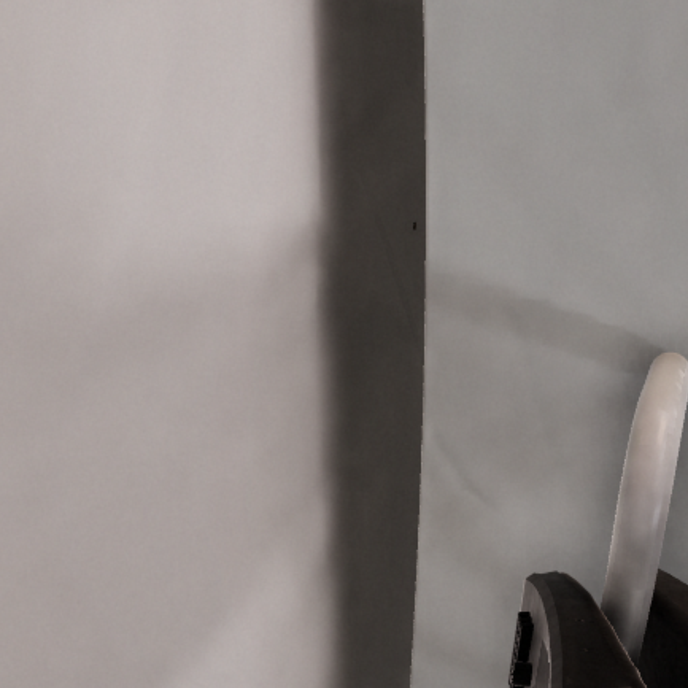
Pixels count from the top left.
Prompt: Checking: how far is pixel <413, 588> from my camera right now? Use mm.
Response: That's 213 millimeters.

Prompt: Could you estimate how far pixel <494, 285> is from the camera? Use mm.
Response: About 122 millimeters.

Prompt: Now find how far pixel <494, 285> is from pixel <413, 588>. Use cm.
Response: It's about 11.6 centimeters.

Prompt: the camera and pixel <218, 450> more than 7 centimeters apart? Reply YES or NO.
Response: YES

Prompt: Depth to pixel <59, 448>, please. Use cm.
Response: 9.0 centimeters from the camera.

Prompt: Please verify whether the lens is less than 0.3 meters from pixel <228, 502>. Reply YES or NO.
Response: YES

